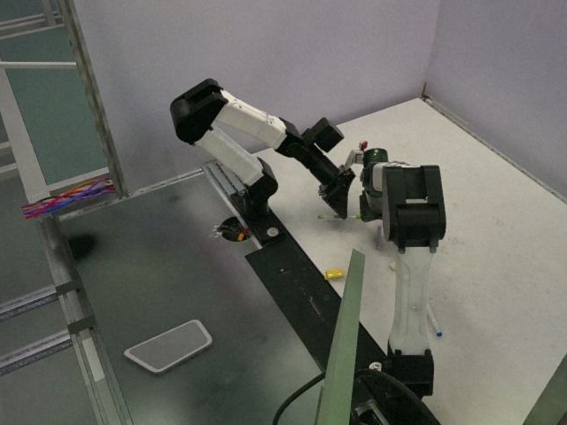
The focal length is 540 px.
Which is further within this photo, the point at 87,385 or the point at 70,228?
the point at 70,228

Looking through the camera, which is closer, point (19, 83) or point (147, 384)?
point (147, 384)

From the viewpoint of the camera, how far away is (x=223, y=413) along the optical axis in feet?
3.392

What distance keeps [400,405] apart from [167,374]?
0.467 m

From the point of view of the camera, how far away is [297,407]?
1.039 meters

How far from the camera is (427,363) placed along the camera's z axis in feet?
3.011

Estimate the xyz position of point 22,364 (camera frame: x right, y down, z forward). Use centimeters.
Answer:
(-55.5, 32.3, 114.3)

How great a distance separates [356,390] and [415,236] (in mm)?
373

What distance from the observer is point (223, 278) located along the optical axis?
1.281 metres

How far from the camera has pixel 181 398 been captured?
1.057 metres

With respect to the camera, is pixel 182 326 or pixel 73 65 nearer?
pixel 182 326

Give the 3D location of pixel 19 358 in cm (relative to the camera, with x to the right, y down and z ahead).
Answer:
(-55.5, 30.7, 113.2)

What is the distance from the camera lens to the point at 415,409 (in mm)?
968

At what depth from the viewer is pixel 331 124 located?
1.286 meters

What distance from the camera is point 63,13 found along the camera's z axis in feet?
3.763

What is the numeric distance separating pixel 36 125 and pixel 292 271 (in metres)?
1.063

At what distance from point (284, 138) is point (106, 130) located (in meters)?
0.471

